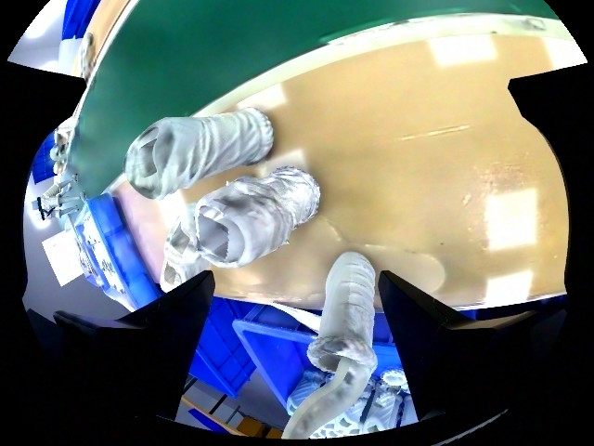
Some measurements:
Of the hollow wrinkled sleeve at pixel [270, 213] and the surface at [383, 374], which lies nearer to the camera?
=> The hollow wrinkled sleeve at pixel [270, 213]
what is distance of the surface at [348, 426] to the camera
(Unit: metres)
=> 0.367 meters
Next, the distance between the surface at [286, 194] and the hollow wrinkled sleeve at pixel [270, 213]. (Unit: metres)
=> 0.043 meters
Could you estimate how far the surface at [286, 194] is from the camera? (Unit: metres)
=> 0.203 meters
